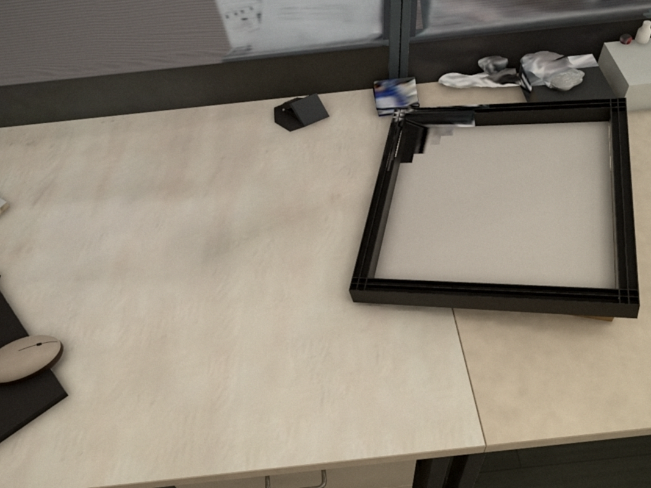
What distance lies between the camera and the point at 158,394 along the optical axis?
0.934 m

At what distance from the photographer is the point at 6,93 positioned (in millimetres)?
1249

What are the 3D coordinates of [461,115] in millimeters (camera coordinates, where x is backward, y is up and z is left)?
(-1175, 233, -246)

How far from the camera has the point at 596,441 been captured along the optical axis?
1.608 m

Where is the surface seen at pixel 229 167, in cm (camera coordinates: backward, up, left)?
(-120.6, 14.3, 18.0)

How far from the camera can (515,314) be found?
3.219 ft

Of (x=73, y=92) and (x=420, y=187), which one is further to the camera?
(x=73, y=92)

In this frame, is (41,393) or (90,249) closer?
(41,393)

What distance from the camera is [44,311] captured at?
103.3cm

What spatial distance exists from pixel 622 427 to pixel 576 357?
11.2 cm

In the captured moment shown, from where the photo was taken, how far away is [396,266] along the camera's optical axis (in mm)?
1027

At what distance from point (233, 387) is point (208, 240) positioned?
11.04 inches

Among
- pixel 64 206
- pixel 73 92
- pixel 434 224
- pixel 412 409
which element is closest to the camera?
pixel 412 409

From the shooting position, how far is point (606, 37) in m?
1.272

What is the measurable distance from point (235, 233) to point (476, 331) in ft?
1.415

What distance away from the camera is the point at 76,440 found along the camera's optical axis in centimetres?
89.9

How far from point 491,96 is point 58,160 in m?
0.853
